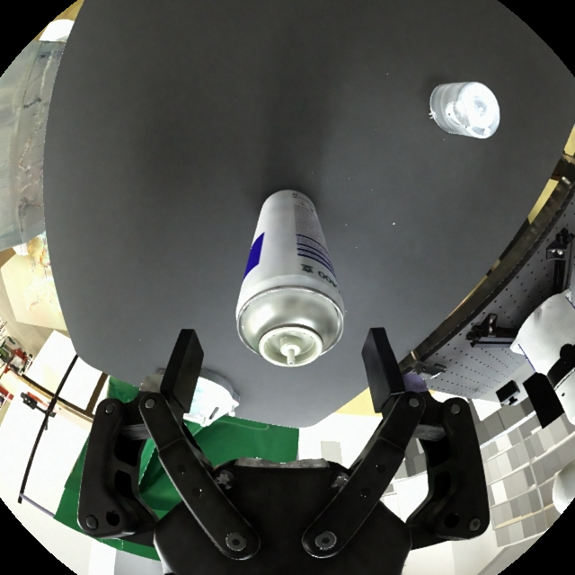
Prompt: distance from camera to the clear cylindrical container seen at [477, 105]? Use centimetres. Roughly is fine.
Response: ~13 cm

Prompt: distance from camera to the spot at [317, 183]? Use centimetres. Roughly is fine.
Response: ~24 cm

Prompt: distance from camera to the spot at [229, 466]? Use centimetres. Roughly is fine.
Response: ~6 cm

Prompt: distance from camera to the spot at [471, 315]? Use centimetres. Roughly is fine.
Response: ~35 cm

